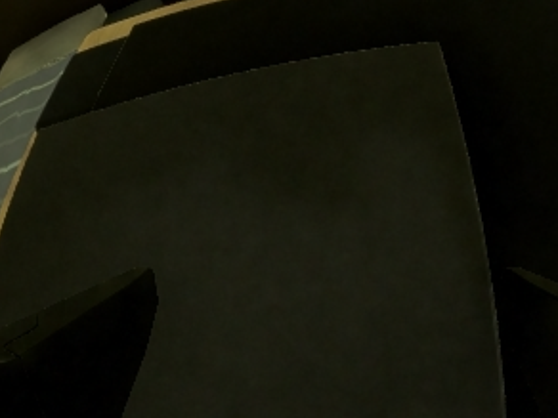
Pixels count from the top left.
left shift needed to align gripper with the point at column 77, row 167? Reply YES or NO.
YES
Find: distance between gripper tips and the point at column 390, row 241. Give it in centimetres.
The fingertips are 4.3 cm from the point at column 390, row 241.
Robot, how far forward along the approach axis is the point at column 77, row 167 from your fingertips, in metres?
Roughly 0.108 m ahead of the tips.
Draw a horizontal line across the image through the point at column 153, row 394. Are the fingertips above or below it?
The fingertips appear above the point at column 153, row 394 in the image.
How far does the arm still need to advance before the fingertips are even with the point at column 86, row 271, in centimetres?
5.8 cm.
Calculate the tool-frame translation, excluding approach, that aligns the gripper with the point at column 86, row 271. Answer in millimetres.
The sideways and vertical offset from the gripper's axis to the point at column 86, row 271 is 96 mm left and 25 mm down.
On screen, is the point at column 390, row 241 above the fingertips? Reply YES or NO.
YES.
